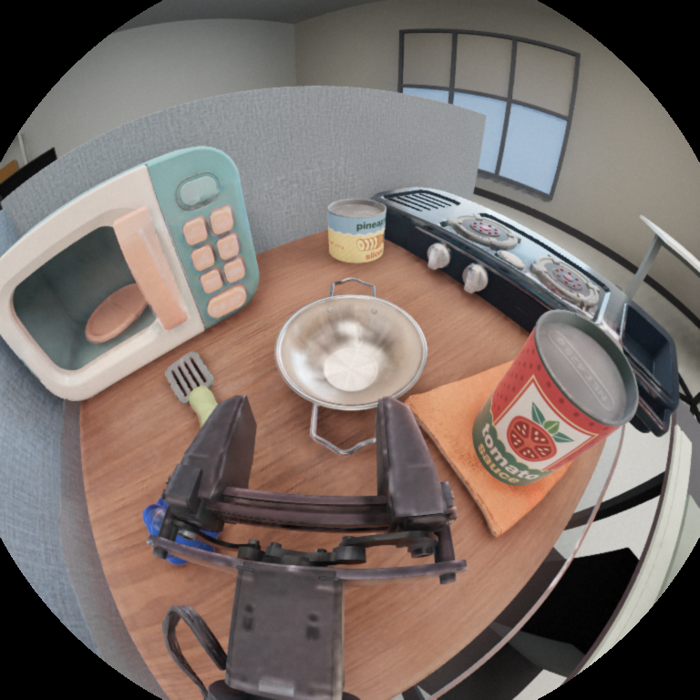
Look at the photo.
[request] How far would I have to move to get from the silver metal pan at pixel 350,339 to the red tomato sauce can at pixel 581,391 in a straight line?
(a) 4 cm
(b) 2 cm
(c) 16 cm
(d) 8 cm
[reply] c
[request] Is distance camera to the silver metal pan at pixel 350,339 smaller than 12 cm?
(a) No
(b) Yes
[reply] a
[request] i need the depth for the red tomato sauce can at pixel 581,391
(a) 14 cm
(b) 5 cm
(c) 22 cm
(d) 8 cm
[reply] d
